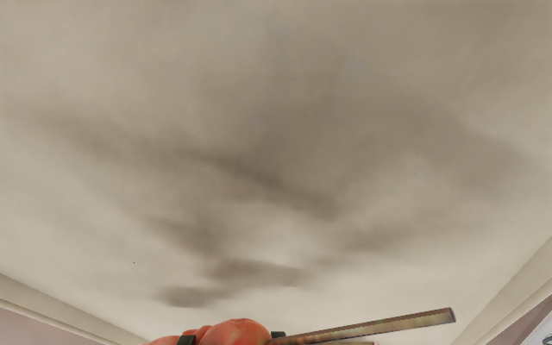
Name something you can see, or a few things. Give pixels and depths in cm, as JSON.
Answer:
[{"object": "meat skewer", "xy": [254, 336], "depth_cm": 12.8}]

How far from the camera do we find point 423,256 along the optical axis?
5.05 inches

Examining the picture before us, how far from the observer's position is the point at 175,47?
0.062m

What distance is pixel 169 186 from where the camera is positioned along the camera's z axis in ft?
0.321

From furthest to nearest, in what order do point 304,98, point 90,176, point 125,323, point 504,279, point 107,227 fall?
point 125,323 → point 504,279 → point 107,227 → point 90,176 → point 304,98

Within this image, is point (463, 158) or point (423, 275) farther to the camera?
point (423, 275)

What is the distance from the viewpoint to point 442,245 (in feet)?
0.395

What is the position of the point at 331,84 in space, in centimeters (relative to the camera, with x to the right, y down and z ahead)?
(1.2, -2.0, 6.7)

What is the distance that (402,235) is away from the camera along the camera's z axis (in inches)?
4.56

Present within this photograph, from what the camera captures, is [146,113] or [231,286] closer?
[146,113]

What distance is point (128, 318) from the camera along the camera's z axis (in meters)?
0.219

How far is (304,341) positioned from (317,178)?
69 millimetres

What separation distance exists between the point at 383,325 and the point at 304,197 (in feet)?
0.163

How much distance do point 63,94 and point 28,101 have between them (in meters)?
0.010

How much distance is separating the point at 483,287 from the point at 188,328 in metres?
0.200

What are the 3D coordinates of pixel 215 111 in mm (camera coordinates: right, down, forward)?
(-15, -15, 74)

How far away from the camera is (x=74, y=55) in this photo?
2.53 inches

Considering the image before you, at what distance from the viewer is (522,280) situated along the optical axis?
5.29 inches
